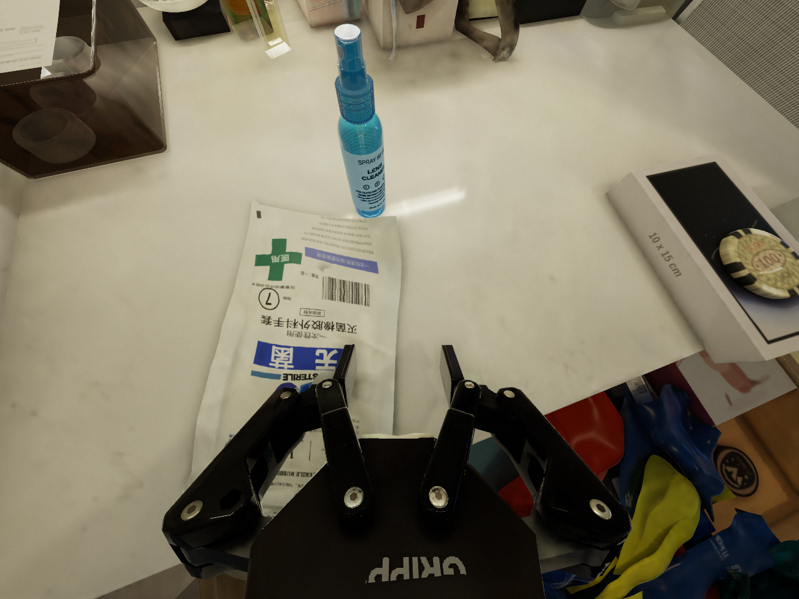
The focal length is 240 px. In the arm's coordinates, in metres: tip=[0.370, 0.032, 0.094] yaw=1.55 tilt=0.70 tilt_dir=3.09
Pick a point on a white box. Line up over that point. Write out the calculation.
White box: at (730, 328)
Spot straight below the gripper: (398, 355)
Gap right in the image ~ 0.251 m
Gap up in the image ~ 0.019 m
Image right, in the arm's axes = (cos(yaw), sin(yaw)) = (cos(1.55), sin(1.55)) = (0.021, 1.000)
Image up, in the arm's axes = (-sin(yaw), cos(yaw)) = (-1.000, 0.021)
Move = gap right * image right + gap up * image up = 0.251 * (0.021, 1.000) + 0.019 * (-1.000, 0.021) = (-0.014, 0.251) m
New position = tip + move = (0.370, 0.032) + (-0.014, 0.251) = (0.356, 0.283) m
Length of the move = sqrt((-0.014)**2 + 0.251**2) = 0.251 m
Lined up to begin with (within 0.02 m)? 0.251 >= 0.02, so no
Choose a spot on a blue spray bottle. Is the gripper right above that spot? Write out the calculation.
Blue spray bottle: at (364, 160)
Spot straight below the gripper: (398, 355)
Gap right in the image ~ -0.026 m
Gap up in the image ~ 0.126 m
Image right, in the arm's axes = (cos(yaw), sin(yaw)) = (cos(1.55), sin(1.55)) = (0.021, 1.000)
Image up, in the arm's axes = (-sin(yaw), cos(yaw)) = (-1.000, 0.021)
Move = gap right * image right + gap up * image up = -0.026 * (0.021, 1.000) + 0.126 * (-1.000, 0.021) = (-0.127, -0.023) m
New position = tip + move = (0.370, 0.032) + (-0.127, -0.023) = (0.243, 0.009) m
Length of the move = sqrt((-0.127)**2 + (-0.023)**2) = 0.129 m
Lined up (within 0.02 m)? 0.129 >= 0.02, so no
